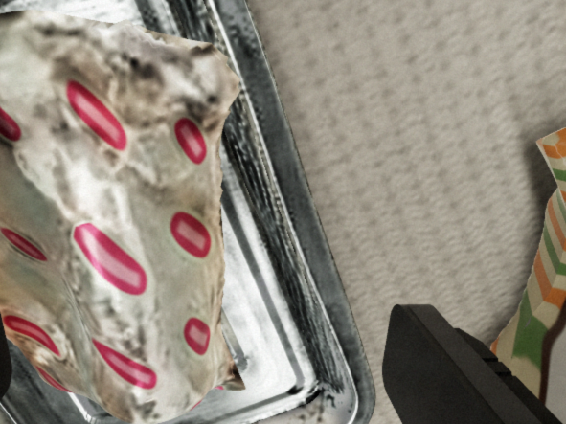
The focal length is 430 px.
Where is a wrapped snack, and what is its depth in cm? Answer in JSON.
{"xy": [98, 170], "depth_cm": 12.6}
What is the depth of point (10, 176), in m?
0.12
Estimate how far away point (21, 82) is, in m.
0.12
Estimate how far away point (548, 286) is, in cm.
18.3
